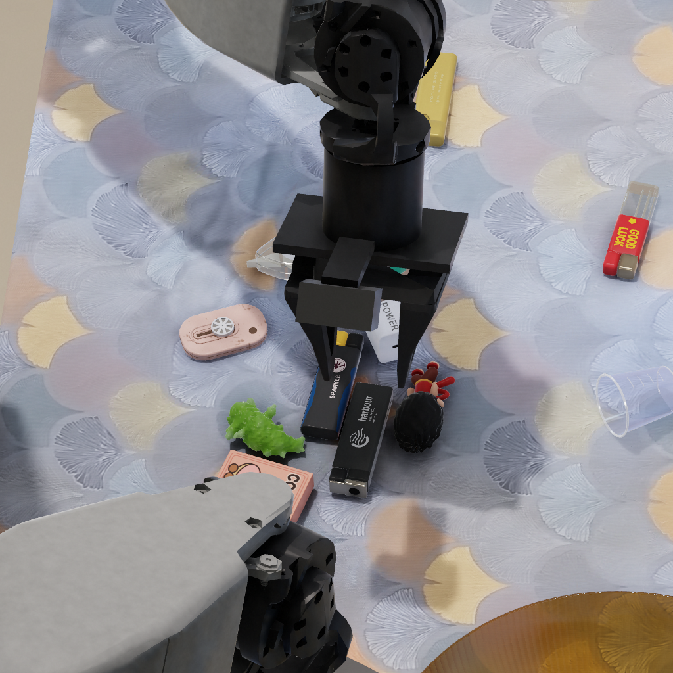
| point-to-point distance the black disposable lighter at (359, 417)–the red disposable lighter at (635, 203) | 25 cm |
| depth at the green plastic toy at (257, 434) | 159 cm |
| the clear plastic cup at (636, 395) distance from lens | 158 cm |
